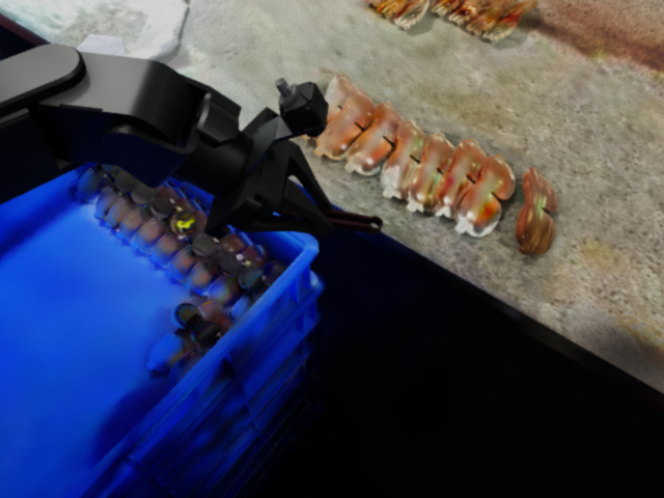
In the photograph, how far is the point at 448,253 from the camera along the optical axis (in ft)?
1.925

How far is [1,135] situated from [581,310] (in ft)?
1.744

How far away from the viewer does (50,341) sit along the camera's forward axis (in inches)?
25.37

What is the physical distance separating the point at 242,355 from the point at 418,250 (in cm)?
24.3

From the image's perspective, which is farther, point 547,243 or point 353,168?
point 353,168

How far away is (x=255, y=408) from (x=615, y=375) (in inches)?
18.37

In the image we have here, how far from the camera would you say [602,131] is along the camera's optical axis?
2.274 feet

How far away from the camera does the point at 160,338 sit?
64.8 centimetres

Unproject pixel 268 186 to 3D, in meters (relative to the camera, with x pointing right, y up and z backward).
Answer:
(-0.048, 0.047, -0.401)

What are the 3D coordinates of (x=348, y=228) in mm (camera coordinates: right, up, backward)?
(14, 18, -475)

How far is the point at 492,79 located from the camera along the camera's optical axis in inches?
29.49

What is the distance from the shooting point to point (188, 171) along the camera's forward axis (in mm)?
396

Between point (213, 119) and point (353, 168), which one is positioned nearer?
point (213, 119)

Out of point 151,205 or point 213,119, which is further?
point 151,205

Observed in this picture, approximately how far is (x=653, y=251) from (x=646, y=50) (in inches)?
14.45

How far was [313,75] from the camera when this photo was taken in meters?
0.753

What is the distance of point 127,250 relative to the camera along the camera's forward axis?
0.720 m

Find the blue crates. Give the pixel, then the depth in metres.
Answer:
(226, 432), 0.745 metres
